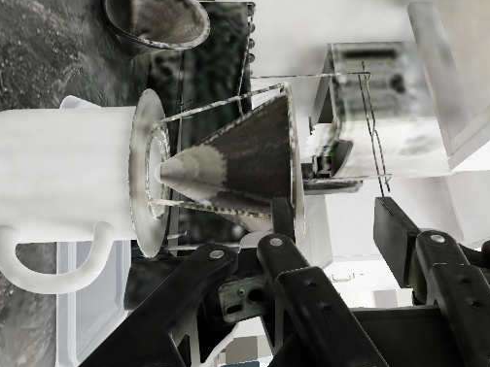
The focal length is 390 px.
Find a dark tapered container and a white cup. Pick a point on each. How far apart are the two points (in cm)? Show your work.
Dark tapered container: pixel (173, 18), depth ≈ 48.0 cm
White cup: pixel (77, 168), depth ≈ 19.1 cm
Gap in the image plane ≈ 16.5 cm
Depth gap = 48.0 - 19.1 = 28.9 cm
Total distance = √(gap in the image plane² + depth gap²) = √(16.5² + 28.9²) = 33.3 cm
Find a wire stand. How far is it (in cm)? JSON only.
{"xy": [154, 116], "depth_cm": 23.2}
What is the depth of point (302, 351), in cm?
8.3
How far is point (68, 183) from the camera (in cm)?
19.0
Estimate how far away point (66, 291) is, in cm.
18.1
